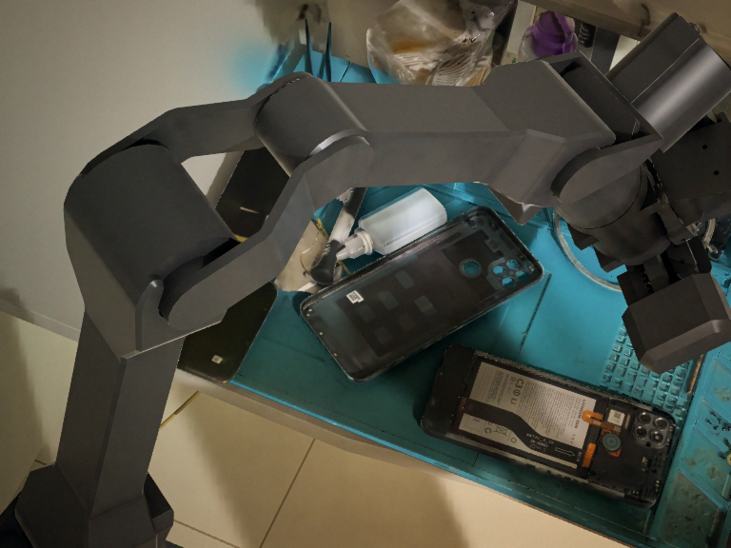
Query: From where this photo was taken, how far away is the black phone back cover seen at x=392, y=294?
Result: Depth: 107.5 centimetres.
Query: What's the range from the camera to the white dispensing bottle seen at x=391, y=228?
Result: The white dispensing bottle seen at x=391, y=228 sits about 108.2 centimetres away.
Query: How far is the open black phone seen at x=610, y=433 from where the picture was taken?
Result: Roughly 101.5 centimetres.
